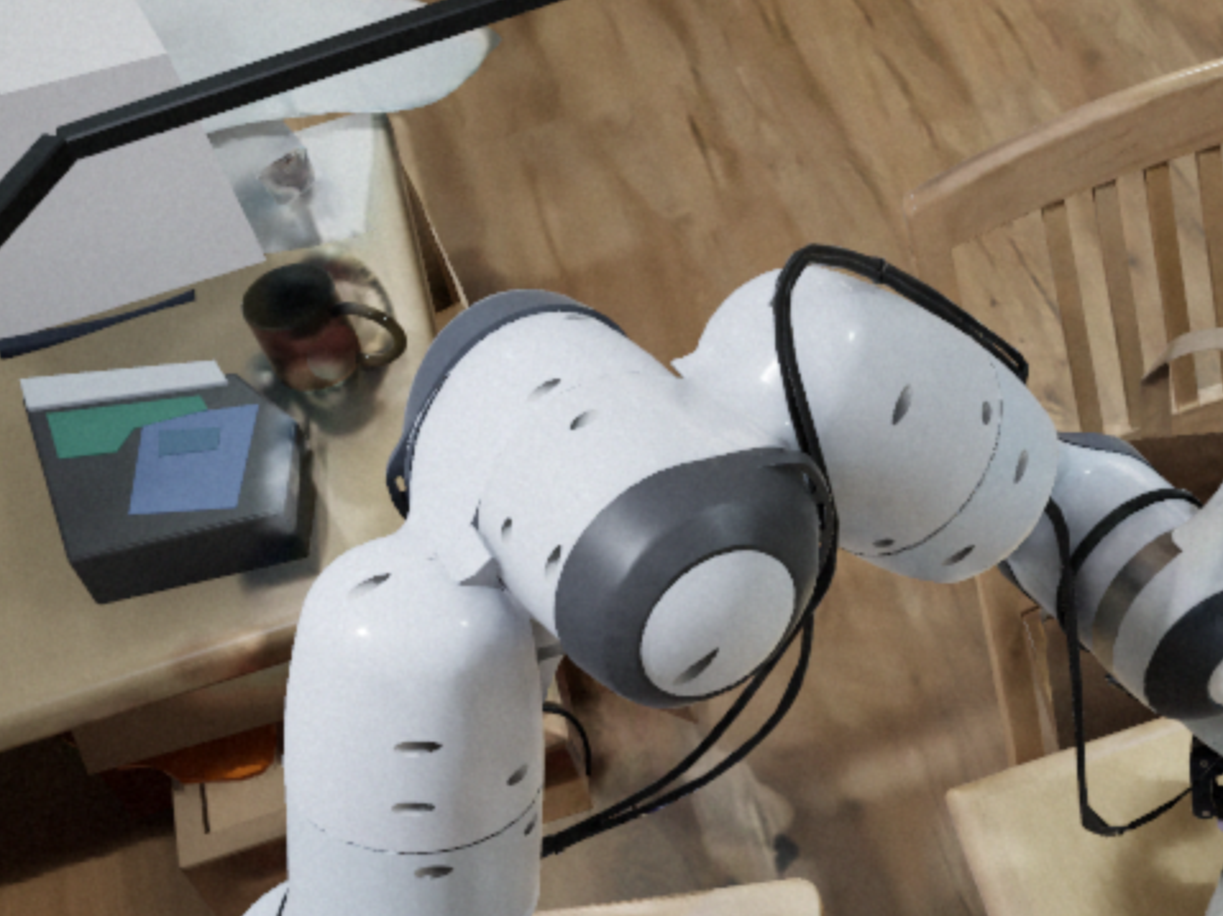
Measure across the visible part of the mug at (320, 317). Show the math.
Actual size ≈ 12.8 cm
Endpoints: (290, 264), (351, 373)
Apparent size = √((351 - 290)² + (373 - 264)²) = 125 px
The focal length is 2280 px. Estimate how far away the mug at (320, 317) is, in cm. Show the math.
Depth = focal length · actual size / apparent size = 2280 · 12.8 / 125 = 233.5 cm
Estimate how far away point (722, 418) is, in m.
0.906
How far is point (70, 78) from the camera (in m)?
2.316
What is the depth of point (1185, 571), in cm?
116.3
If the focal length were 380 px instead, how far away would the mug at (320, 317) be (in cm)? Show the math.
Depth = focal length · actual size / apparent size = 380 · 12.8 / 125 = 38.9 cm
